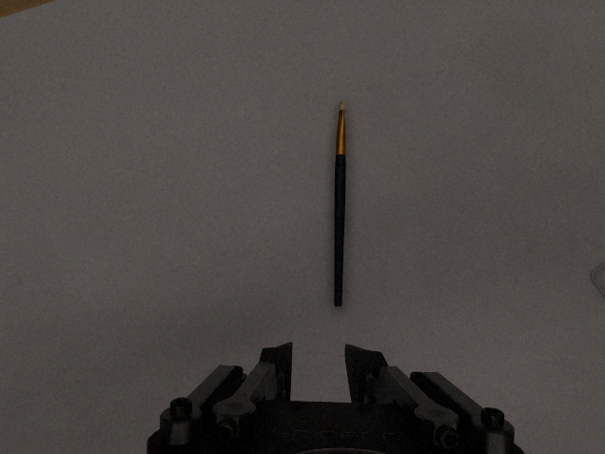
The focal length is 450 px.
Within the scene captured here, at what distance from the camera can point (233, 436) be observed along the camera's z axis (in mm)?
108

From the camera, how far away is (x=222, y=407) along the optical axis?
0.12 m

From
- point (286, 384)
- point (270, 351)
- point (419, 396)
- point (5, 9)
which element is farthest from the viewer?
point (5, 9)

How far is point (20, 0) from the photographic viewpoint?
38.7cm

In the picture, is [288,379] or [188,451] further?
[288,379]

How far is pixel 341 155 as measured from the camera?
1.066ft

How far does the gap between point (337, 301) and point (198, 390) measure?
187 millimetres

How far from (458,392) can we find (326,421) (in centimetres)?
3.9

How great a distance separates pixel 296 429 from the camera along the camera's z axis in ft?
0.39

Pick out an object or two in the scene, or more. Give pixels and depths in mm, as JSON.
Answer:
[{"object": "brush", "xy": [341, 140], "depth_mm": 327}]

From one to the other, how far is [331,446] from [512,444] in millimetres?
43

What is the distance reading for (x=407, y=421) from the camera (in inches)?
4.93

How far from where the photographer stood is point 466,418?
0.12 metres

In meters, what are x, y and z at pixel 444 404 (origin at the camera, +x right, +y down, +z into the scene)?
(0.041, 0.051, 0.131)

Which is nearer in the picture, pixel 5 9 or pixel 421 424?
pixel 421 424

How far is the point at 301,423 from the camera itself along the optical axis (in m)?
0.12

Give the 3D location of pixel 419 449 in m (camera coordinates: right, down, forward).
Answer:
(0.029, 0.054, 0.110)

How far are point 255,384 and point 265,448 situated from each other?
0.083 feet
